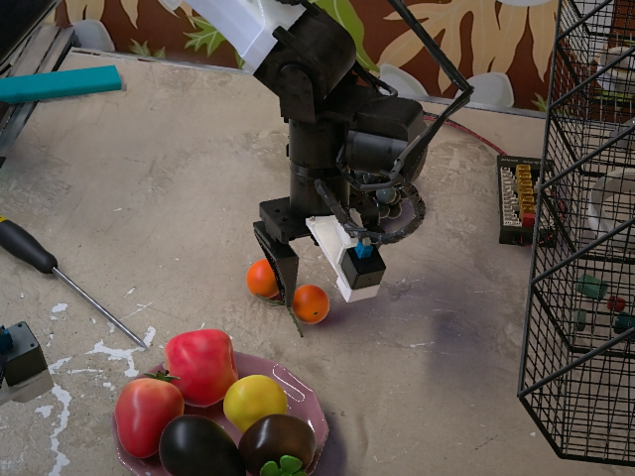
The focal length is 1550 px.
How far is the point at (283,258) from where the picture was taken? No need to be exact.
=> The range from the camera to the point at (283,258) is 1.5 m.
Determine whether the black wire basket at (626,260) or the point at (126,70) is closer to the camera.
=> From the camera's viewpoint, the closer of the black wire basket at (626,260) and the point at (126,70) is the black wire basket at (626,260).
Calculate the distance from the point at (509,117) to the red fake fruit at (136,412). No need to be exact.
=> The distance of the point at (509,117) from the red fake fruit at (136,412) is about 0.7 m.
